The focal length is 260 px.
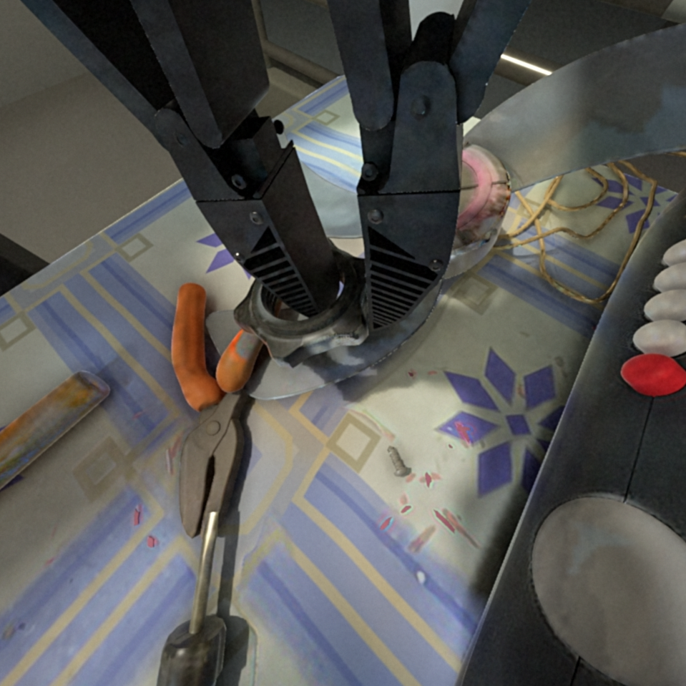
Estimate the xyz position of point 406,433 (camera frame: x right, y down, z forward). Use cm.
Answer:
(3.8, 5.3, 15.3)

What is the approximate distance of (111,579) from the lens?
13.2cm

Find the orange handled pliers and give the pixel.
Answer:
[199,463]

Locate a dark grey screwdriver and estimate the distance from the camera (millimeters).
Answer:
(191, 680), 102 millimeters

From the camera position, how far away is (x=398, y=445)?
0.494 ft

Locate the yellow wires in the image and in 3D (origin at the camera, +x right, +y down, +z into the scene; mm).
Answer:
[576, 235], at (177, -82, 192)

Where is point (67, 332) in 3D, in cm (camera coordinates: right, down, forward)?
(-19.8, -0.8, 18.5)

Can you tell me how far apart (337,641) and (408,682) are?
0.108 feet

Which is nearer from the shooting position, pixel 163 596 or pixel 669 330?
pixel 669 330

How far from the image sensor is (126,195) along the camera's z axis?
124.0 cm

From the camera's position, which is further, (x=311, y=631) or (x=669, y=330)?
(x=311, y=631)

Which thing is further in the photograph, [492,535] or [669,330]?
[492,535]

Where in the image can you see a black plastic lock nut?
(341,315)

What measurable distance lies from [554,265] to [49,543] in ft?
1.18

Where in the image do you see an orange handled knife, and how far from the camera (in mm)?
(63, 409), 146 mm

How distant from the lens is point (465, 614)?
0.12 meters

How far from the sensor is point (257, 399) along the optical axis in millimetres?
163

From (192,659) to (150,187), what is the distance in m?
1.72

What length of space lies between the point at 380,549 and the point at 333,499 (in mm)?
32

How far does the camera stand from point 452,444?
15.0 cm

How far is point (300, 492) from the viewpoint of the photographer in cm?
14.3

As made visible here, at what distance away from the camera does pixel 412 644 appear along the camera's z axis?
0.12 metres
